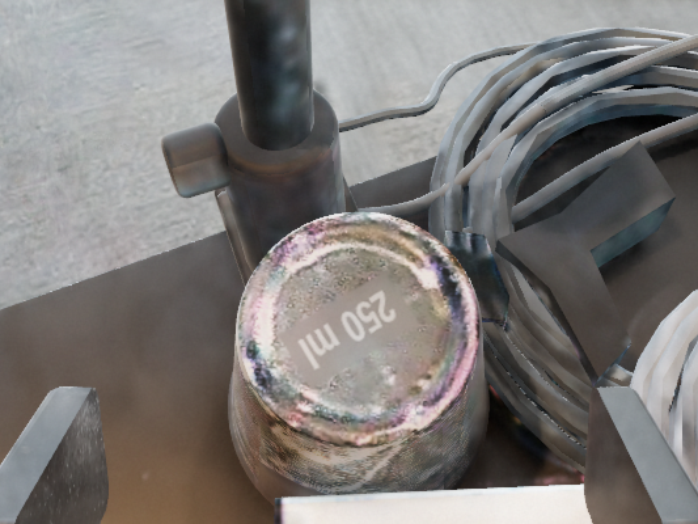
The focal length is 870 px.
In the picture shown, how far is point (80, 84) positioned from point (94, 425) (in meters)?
1.259

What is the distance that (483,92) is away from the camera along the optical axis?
12.20 inches

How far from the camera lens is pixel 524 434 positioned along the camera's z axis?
0.259 m

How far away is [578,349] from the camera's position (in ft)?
0.819

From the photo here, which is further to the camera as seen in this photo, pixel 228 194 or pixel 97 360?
pixel 97 360

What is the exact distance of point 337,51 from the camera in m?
1.320

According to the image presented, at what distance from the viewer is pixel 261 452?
220 mm

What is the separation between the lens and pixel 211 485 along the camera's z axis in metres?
0.256

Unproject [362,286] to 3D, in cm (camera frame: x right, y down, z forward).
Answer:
(0.3, 0.6, 19.9)

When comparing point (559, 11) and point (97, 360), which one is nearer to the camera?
point (97, 360)

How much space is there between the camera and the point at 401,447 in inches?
7.43

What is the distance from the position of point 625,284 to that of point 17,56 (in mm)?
1256

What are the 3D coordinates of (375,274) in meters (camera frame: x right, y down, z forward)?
(0.006, 0.003, 0.200)

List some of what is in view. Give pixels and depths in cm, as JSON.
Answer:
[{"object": "cord", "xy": [575, 93], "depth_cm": 29.8}, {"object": "cup", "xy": [381, 372], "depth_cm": 19.1}]

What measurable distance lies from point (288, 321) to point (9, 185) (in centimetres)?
113.1

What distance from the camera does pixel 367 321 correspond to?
195 millimetres

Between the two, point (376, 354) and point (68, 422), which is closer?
point (68, 422)

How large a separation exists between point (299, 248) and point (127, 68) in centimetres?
119.9
